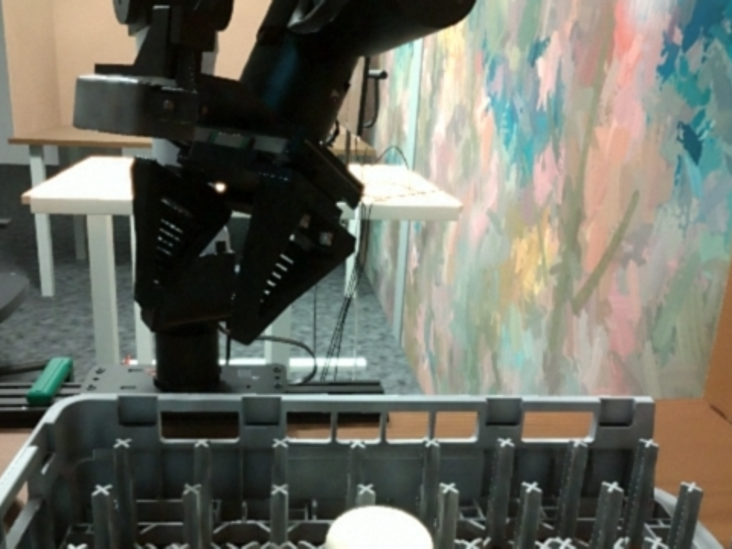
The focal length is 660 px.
[request] What's the range from the camera to point column 621, row 183 in metres?
[reply] 1.05
[request] Which of the two, point column 537, row 183 or point column 462, row 392, is further from the camera?
[reply] point column 462, row 392
[request] Depth to point column 455, row 144, please. Measure in metres.
[reply] 2.07
[request] Judging from the image, how far is point column 154, row 330 from point column 455, row 144 in metres?
[reply] 1.60
[request] How far does the camera sit from point column 154, row 330 in metres?
[reply] 0.61
[request] depth of point column 638, row 507
Measure in metres.
[reply] 0.50
[request] How far from the camera would you say point column 478, row 44 is in metres?
[reply] 1.86
[request] If I drew a straight line from point column 638, row 507 to point column 621, row 183, how long would it be in metres?
[reply] 0.67
